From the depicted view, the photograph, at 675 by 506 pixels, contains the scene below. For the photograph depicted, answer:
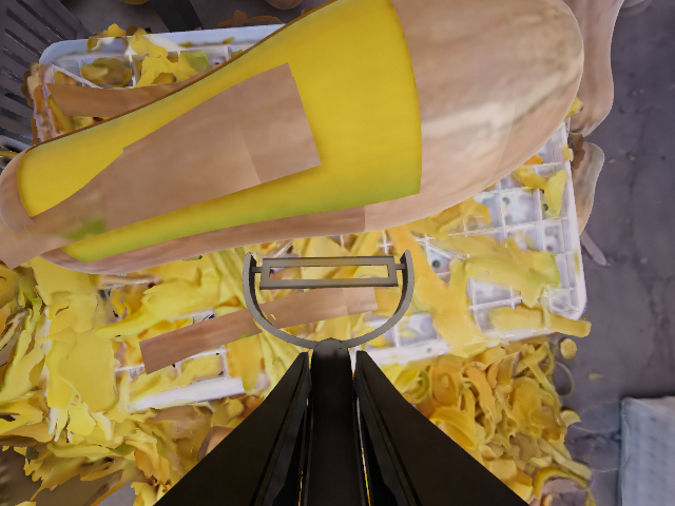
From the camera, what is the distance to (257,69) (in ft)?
0.34

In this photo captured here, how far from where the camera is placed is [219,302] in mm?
215

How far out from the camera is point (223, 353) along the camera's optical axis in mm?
216

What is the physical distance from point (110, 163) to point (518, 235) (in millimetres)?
339

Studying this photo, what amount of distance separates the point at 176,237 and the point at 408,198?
0.447 feet

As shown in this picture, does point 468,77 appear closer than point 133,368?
Yes

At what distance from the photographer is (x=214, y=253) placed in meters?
0.21

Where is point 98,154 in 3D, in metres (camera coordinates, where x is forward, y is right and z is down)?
(0.116, -0.122, -0.051)

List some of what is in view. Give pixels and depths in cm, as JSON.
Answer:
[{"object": "peeler", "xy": [332, 462], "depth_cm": 7.7}]

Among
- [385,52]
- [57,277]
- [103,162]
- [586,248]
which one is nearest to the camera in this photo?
[385,52]

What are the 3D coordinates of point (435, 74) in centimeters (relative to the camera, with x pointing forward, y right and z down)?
(9.3, 4.0, -7.3)

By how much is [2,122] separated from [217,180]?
0.34 m

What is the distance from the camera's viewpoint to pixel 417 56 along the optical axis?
9.1 centimetres

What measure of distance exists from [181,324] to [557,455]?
0.83 metres

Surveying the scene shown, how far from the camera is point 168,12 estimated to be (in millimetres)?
380

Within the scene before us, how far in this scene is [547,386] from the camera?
20.87 inches

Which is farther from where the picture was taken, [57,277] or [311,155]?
[57,277]

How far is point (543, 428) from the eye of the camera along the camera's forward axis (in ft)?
1.72
